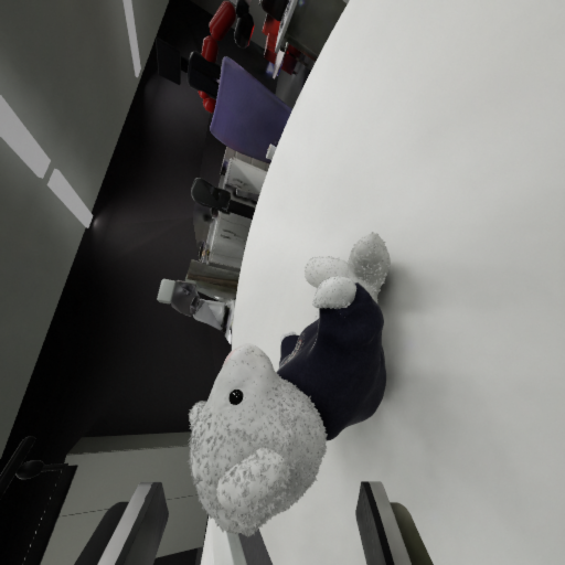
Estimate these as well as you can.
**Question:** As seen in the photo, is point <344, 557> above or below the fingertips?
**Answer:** In the photo, point <344, 557> is below the fingertips.

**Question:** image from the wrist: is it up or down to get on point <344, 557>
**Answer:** Should be down.

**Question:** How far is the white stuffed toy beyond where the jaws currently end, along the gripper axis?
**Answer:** Still 6.1 cm.

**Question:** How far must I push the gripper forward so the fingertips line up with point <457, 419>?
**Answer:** 7.2 cm in the pointing direction.

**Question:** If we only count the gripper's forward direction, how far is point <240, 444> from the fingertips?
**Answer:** 3.7 cm more.

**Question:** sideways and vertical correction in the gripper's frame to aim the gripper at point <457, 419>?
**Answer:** The alignment correction needed for point <457, 419> in the end effector's frame is 14.9 cm right and 5.9 cm down.

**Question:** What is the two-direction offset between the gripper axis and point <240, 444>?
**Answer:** It's 1.9 cm left and 3.7 cm down in the gripper's frame.

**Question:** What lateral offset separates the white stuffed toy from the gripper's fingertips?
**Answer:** 2.2 cm right.

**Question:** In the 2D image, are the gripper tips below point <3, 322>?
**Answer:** Yes.

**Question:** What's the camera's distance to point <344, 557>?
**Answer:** Depth: 24.6 cm.

